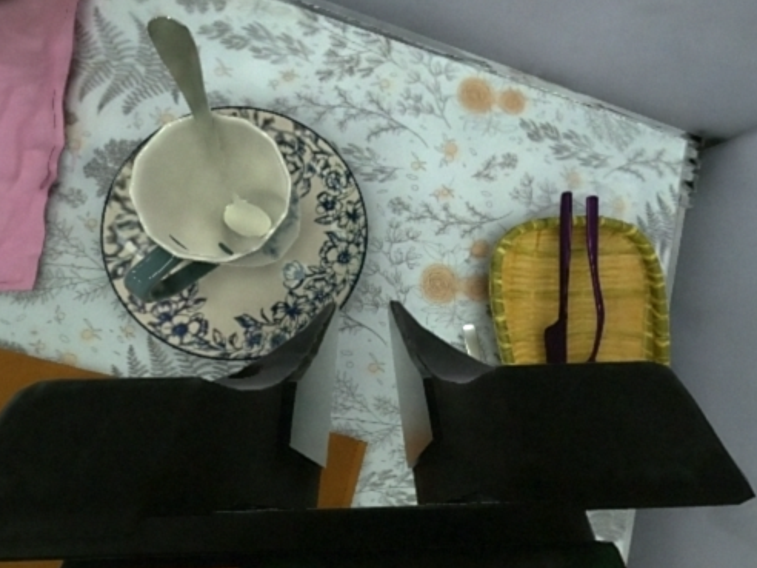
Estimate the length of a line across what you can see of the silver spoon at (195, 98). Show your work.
Actual size ≈ 15.4 cm
Edge pixels: (160, 15), (254, 236)
Apparent size = sqrt((254 - 160)^2 + (236 - 15)^2) = 240 px
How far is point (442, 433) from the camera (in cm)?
6.0
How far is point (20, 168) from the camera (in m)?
0.256
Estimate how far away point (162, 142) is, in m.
0.163
